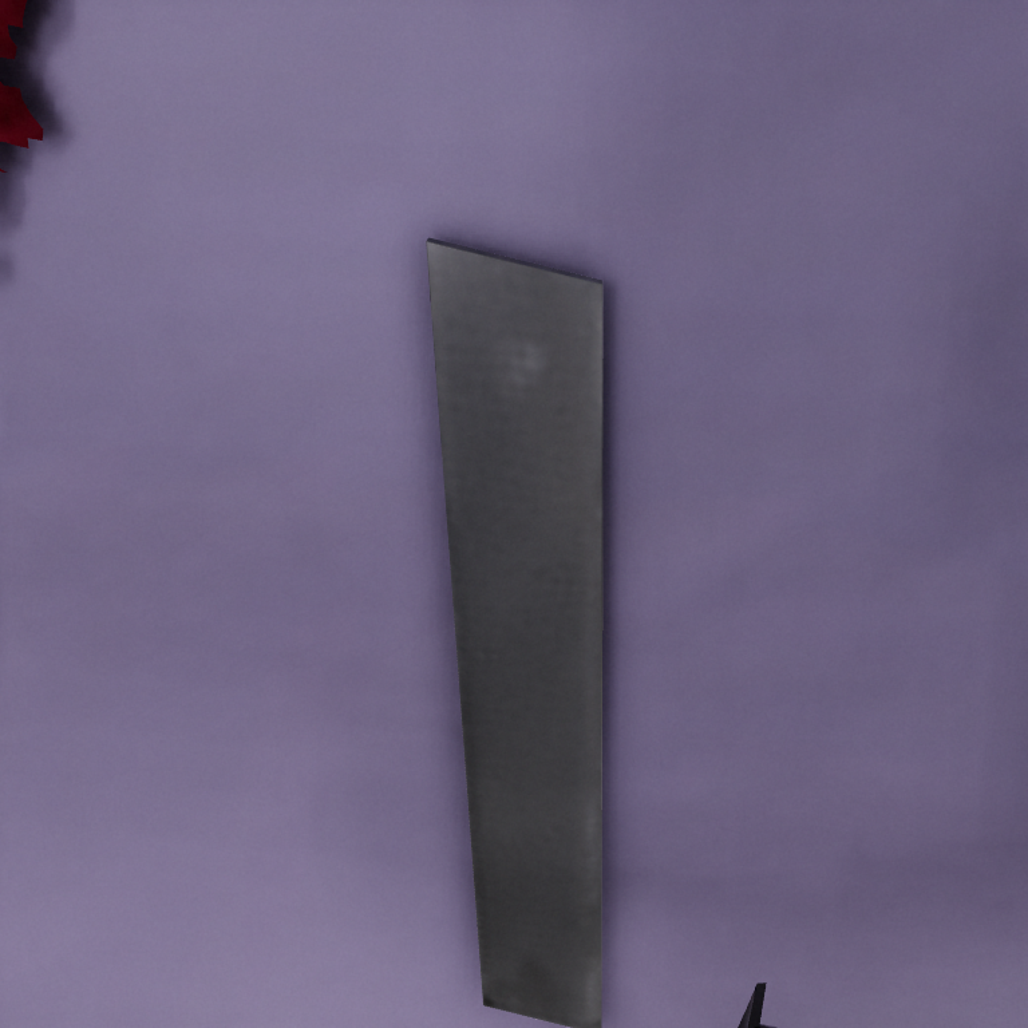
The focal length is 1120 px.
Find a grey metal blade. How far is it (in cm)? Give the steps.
Location: (546, 827)
Opposite edges: (455, 637), (602, 626)
Apparent span = √((602 - 455)² + (637 - 626)²) = 147 px
Real span ≈ 1.6 cm
Depth = focal length × real span / apparent span = 1120 × 1.6 / 147 = 12.2 cm
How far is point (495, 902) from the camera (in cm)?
13.7
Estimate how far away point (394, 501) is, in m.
0.116
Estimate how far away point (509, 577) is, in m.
0.116
